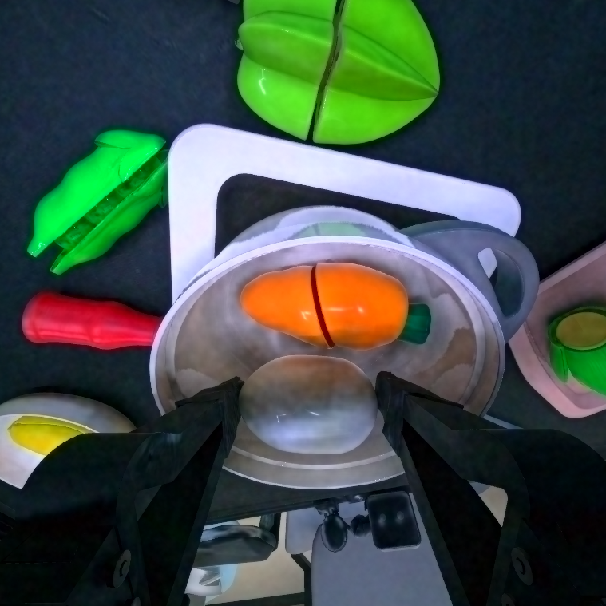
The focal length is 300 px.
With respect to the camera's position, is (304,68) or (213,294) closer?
(304,68)

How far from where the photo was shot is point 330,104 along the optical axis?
108mm

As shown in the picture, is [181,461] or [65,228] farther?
[65,228]

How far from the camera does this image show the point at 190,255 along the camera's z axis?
5.43 inches

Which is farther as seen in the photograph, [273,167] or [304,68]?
[273,167]

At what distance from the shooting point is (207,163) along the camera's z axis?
0.118 m

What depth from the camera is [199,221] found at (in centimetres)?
13.0

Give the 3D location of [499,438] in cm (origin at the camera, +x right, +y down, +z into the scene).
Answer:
(4.1, 2.8, 6.1)

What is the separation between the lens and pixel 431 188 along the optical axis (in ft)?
0.404

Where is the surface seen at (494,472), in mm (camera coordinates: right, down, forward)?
(40, 36, 62)

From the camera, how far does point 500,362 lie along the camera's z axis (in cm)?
9.2

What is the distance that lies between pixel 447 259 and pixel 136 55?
15.2cm

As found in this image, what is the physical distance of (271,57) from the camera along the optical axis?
3.78 inches

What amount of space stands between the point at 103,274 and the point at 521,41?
9.45 inches

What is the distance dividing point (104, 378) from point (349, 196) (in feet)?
0.735

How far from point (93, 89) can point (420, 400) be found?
0.188 metres

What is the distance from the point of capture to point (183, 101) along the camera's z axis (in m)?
0.135
